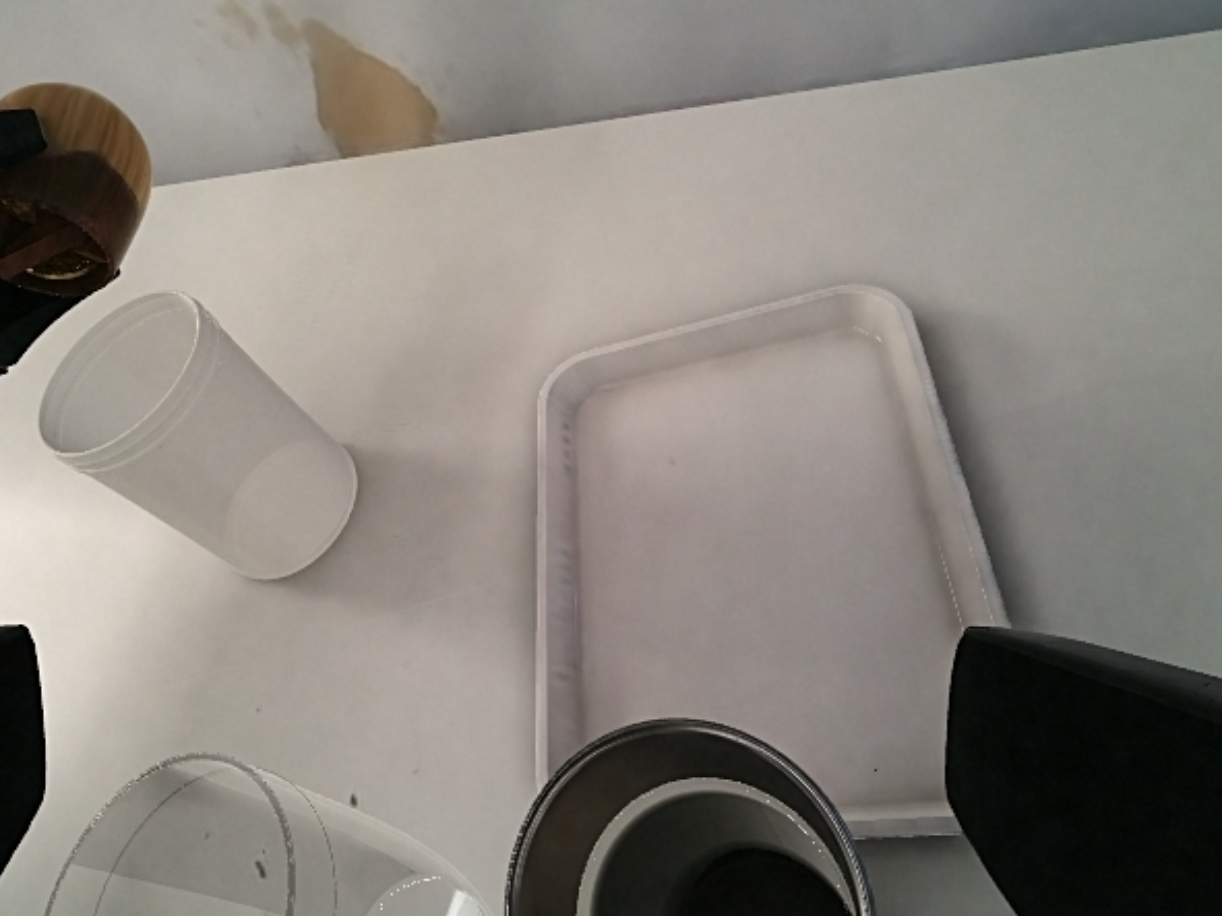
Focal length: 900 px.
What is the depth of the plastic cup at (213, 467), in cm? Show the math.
Actual size ~ 16.6 cm
Edges: (81, 335), (309, 563)
Size in pixels = sqrt((309 - 81)**2 + (563 - 335)**2) = 322 px
Distance = focal length * actual size / size in pixels = 900 * 16.6 / 322 = 46.4 cm
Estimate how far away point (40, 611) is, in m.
0.575
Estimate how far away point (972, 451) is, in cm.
37.2
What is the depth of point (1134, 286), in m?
0.380
